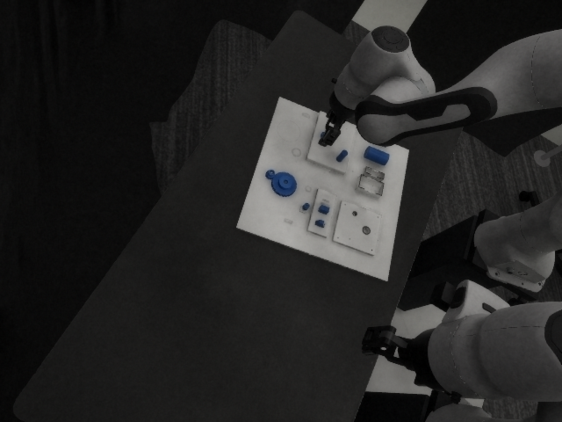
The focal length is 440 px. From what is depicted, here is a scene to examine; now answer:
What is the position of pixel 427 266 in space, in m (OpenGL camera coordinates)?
(0.435, -0.166, -1.319)

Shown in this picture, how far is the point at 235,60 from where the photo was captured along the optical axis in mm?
2088

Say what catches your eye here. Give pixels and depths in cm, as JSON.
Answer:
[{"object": "large blue cylinder", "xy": [371, 153], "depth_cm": 113.9}, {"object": "large blue gear", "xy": [283, 190], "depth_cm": 105.4}]

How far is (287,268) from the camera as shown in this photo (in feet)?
3.304

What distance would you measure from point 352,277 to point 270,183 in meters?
0.295

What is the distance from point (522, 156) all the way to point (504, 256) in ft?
5.164

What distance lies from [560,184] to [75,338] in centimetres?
249.8

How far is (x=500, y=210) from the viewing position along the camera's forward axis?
87.48 inches

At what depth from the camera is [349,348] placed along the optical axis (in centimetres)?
98.3

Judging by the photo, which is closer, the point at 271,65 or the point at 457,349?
the point at 457,349

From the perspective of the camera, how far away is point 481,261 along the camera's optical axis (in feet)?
3.715

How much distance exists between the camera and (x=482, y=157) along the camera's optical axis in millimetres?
2311

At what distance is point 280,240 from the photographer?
101.8 cm

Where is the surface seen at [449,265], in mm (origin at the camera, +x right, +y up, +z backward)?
(460, -148, -1213)

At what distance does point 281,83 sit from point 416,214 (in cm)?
49.8

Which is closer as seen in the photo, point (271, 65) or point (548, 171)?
point (271, 65)

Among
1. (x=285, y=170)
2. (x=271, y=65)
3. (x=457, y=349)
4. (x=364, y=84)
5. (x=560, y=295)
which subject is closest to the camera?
(x=457, y=349)

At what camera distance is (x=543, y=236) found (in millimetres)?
981
